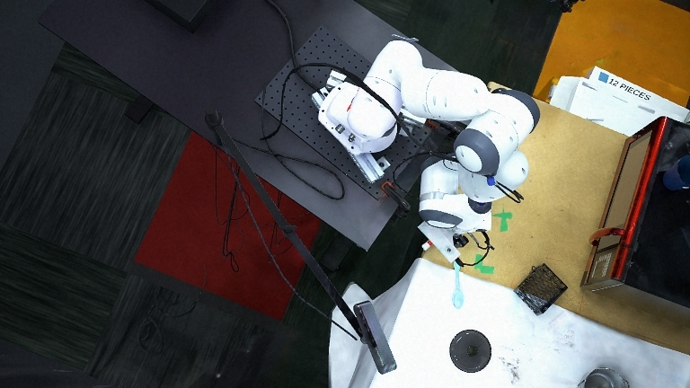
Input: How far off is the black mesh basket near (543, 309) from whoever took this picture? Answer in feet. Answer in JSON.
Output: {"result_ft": 7.8}
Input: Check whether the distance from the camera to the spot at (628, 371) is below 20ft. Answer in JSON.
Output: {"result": true}
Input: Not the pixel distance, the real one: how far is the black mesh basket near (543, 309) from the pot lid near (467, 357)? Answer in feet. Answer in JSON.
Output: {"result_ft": 0.9}
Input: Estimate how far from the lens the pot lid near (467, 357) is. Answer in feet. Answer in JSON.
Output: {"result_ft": 7.6}
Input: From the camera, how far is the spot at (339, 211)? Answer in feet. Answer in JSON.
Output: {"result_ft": 7.5}
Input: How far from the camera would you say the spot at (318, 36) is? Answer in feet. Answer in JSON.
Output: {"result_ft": 7.8}
